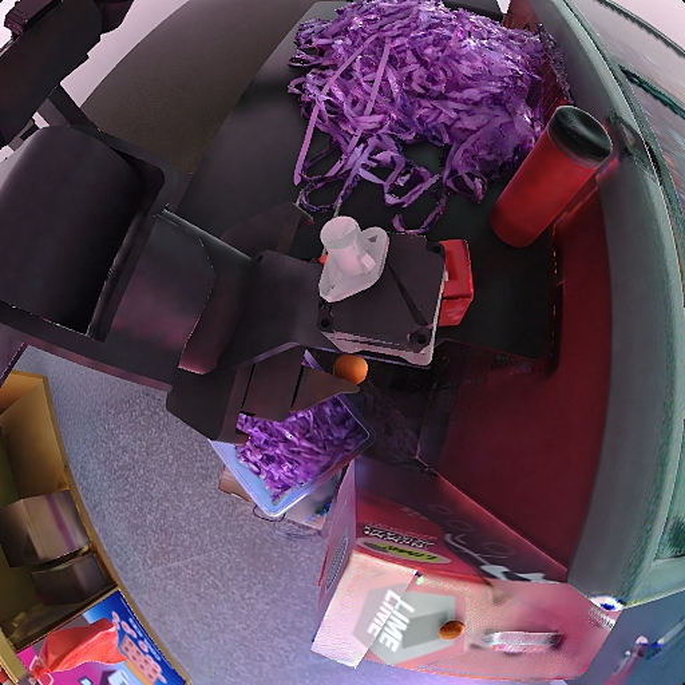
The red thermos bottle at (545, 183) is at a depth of 0.245 metres.
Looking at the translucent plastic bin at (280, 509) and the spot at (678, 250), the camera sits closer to the spot at (678, 250).
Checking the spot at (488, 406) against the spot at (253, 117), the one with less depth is the spot at (253, 117).
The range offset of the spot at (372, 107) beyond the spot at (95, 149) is 0.311 metres.
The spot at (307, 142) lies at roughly 0.393 metres from the camera.
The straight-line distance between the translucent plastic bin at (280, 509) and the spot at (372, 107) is 0.737 metres.
